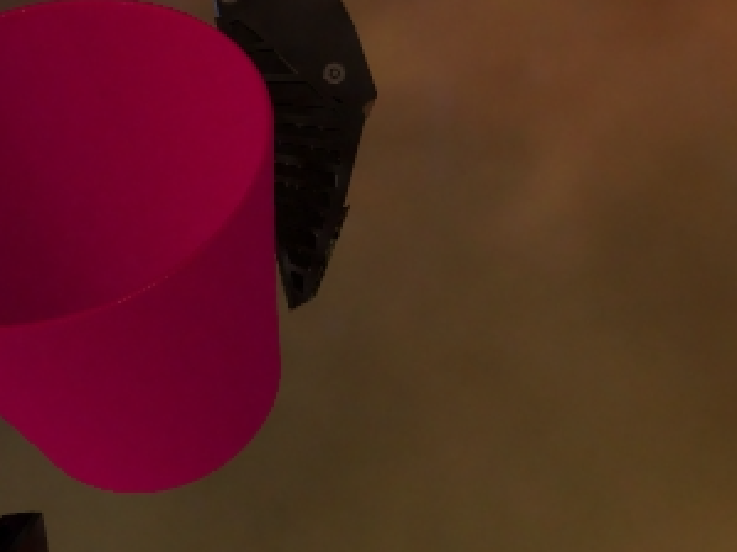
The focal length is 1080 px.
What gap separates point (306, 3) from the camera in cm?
23.5

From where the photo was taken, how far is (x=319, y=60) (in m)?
0.23

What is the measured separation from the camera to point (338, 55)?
0.23m

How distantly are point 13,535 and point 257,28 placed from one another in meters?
0.13

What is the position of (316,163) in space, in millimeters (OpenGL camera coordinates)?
(-11, 24, -233)

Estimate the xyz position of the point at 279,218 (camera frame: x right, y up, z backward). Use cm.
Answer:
(-1.8, 1.2, -23.2)

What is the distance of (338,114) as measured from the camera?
0.23 m

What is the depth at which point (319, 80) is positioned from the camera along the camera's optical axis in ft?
0.77

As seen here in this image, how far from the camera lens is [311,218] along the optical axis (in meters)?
0.23

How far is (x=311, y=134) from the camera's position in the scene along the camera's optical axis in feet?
0.77

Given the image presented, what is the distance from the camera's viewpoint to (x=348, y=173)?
0.765 ft

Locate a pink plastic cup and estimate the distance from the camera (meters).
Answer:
[57, 208], 0.253 meters
